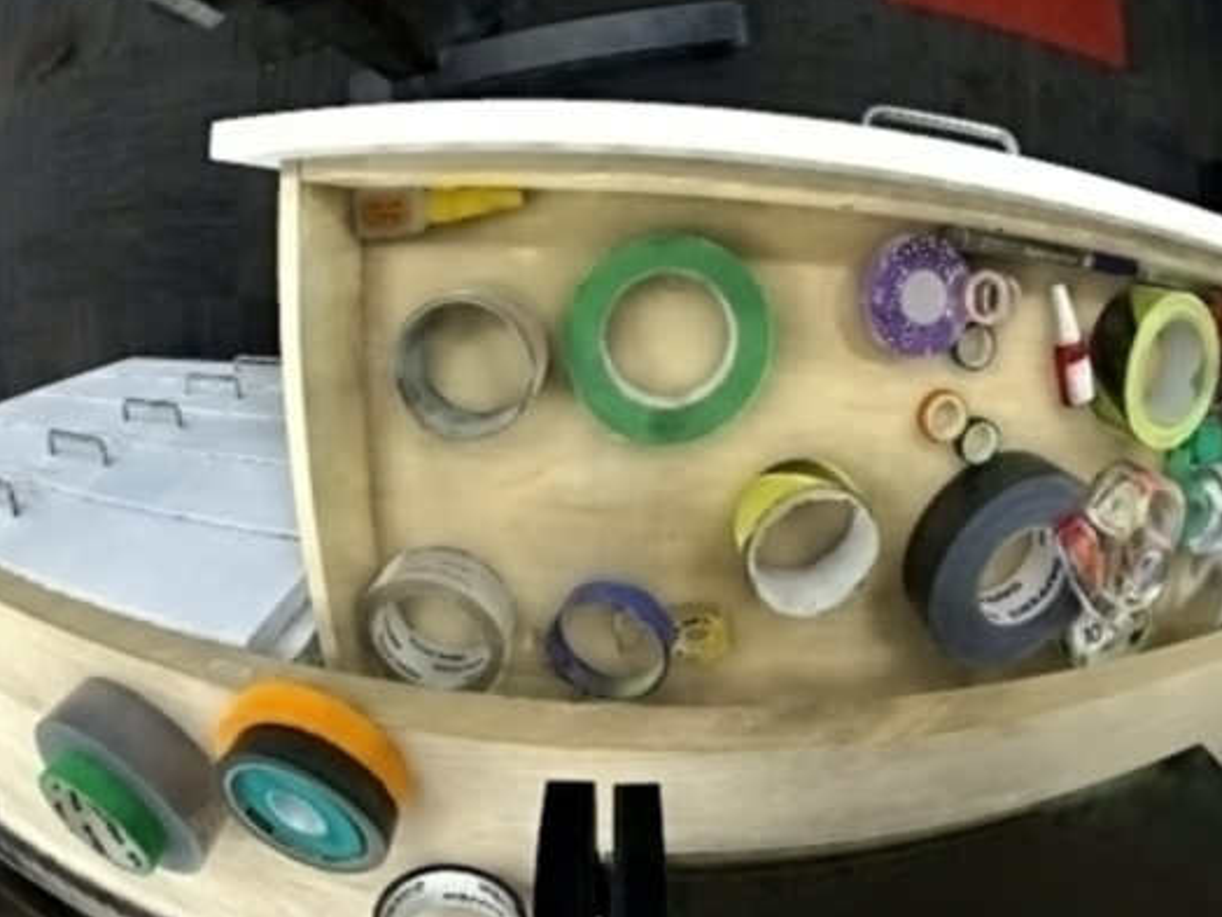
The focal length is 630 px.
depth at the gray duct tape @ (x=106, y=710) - 0.249 metres
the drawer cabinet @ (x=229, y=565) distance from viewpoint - 0.385 metres
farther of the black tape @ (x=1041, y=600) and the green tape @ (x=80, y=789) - the black tape
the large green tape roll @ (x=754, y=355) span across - 0.118 metres
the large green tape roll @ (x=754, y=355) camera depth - 0.348 metres
